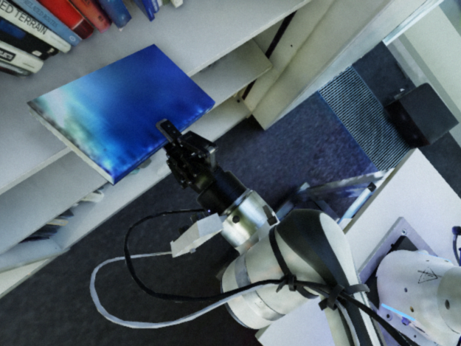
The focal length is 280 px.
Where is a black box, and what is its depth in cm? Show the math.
Location: (412, 112)
Endpoints: (399, 130), (441, 99)
Size in pixels = √((441 - 399)² + (130 - 99)²) = 52 px
True size ≈ 29.4 cm
Distance from the camera = focal length × true size / size in pixels = 280 × 29.4 / 52 = 158.3 cm
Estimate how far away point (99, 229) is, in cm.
116.7
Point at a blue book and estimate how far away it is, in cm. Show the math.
Location: (85, 113)
Endpoints: (94, 71), (157, 151)
Size in pixels = √((157 - 94)² + (151 - 71)²) = 102 px
True size ≈ 15.5 cm
Distance from the camera = focal length × true size / size in pixels = 280 × 15.5 / 102 = 42.5 cm
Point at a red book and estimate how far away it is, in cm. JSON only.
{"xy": [71, 12], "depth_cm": 42.8}
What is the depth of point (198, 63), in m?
0.547
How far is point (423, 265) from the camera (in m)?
0.543
